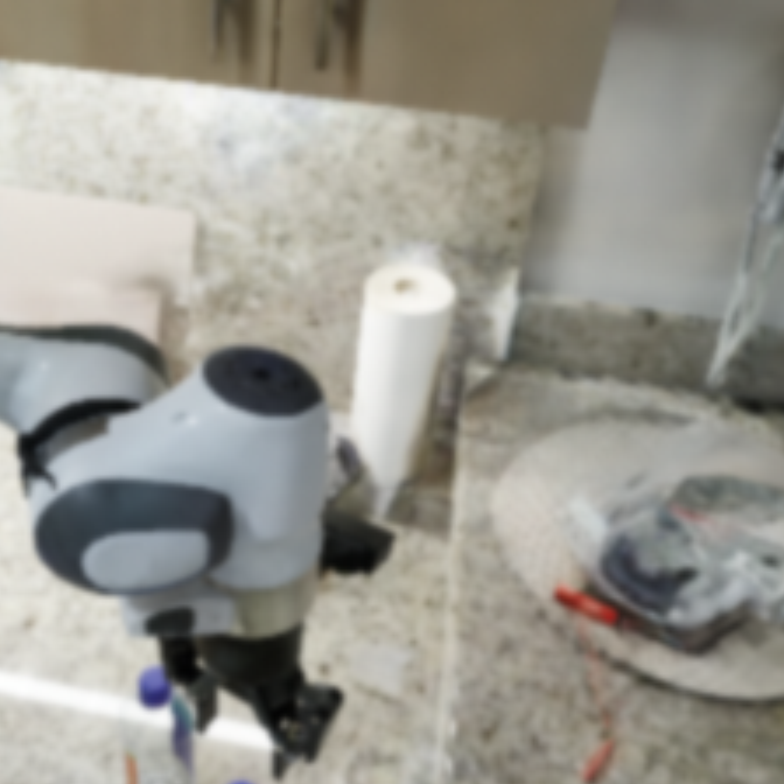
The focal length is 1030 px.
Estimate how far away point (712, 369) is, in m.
1.327
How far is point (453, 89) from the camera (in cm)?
90.2
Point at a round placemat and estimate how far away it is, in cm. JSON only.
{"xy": [540, 523], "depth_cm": 115.5}
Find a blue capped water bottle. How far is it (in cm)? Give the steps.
Position in the image: (155, 743)
Edge pixels: (123, 756), (195, 756)
Span in pixels = 195 - 123 = 72 px
True span ≈ 6.5 cm
Depth = focal length * true span / span in pixels = 1030 * 6.5 / 72 = 93.0 cm
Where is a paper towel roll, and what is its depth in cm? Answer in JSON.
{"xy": [404, 341], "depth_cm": 122.8}
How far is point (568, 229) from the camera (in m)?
1.311
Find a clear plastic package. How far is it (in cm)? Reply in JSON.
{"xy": [750, 540], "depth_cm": 109.4}
